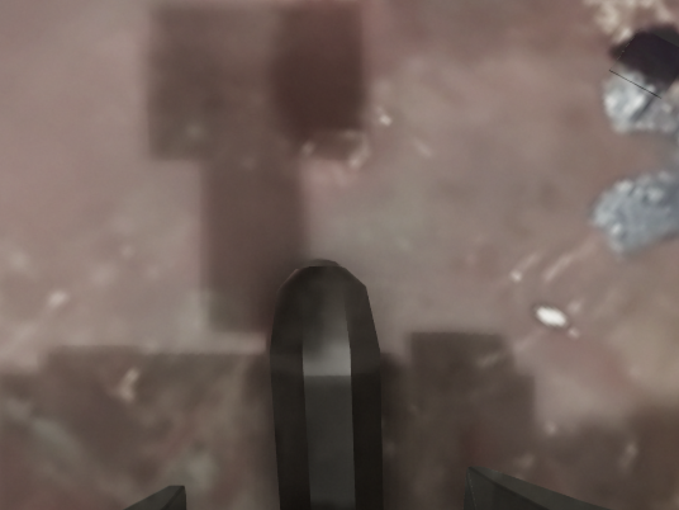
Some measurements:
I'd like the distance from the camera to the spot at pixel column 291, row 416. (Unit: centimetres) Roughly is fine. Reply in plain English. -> The z-distance from the camera to the spot at pixel column 291, row 416 is 14cm.
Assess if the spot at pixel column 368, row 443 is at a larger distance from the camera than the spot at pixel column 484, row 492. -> Yes.
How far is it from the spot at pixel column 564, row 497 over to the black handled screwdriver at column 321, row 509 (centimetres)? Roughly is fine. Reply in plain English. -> The distance of the spot at pixel column 564, row 497 from the black handled screwdriver at column 321, row 509 is about 5cm.
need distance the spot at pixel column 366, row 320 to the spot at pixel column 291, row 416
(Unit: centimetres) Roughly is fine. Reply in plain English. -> The distance from the spot at pixel column 366, row 320 to the spot at pixel column 291, row 416 is 2cm.
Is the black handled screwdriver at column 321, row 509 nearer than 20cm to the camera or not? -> Yes.
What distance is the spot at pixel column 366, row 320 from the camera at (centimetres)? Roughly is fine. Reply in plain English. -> The spot at pixel column 366, row 320 lies at roughly 14cm from the camera.
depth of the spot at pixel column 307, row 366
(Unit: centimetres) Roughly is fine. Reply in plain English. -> The spot at pixel column 307, row 366 lies at roughly 14cm from the camera.
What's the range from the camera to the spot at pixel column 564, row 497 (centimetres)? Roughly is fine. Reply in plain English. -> Seen from the camera, the spot at pixel column 564, row 497 lies at a depth of 10cm.
